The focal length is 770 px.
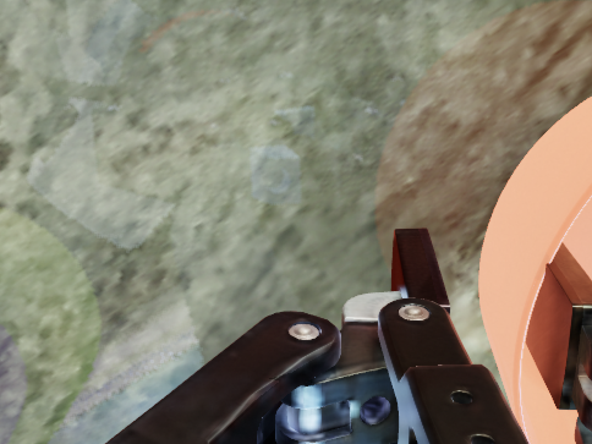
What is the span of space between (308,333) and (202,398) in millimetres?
23

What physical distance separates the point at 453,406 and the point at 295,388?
27 mm

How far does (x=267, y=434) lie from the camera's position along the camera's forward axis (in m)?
0.130

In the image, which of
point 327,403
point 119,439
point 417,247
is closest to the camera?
point 119,439

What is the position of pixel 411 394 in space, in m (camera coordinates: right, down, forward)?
(0.015, 0.022, 0.099)

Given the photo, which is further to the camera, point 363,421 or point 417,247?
point 417,247

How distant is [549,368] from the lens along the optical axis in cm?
14.6

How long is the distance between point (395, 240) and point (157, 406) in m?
0.075

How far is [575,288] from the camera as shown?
0.139m

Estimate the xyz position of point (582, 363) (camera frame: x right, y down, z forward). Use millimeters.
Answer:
(50, 25, 132)

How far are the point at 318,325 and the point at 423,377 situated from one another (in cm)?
2.6

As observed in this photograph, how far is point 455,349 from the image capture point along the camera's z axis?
4.52 inches

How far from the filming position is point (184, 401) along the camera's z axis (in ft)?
0.339

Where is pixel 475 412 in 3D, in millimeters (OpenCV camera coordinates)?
(22, 23, 93)

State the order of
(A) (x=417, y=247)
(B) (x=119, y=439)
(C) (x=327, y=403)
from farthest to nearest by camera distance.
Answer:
(A) (x=417, y=247) → (C) (x=327, y=403) → (B) (x=119, y=439)

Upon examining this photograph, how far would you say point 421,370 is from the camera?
102mm

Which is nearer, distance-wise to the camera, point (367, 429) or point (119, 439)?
point (119, 439)

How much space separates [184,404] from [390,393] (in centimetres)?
3.7

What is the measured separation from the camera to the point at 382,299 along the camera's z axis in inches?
5.59

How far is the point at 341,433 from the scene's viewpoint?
12.4 cm

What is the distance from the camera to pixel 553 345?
144 millimetres

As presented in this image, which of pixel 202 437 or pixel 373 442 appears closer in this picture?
pixel 202 437
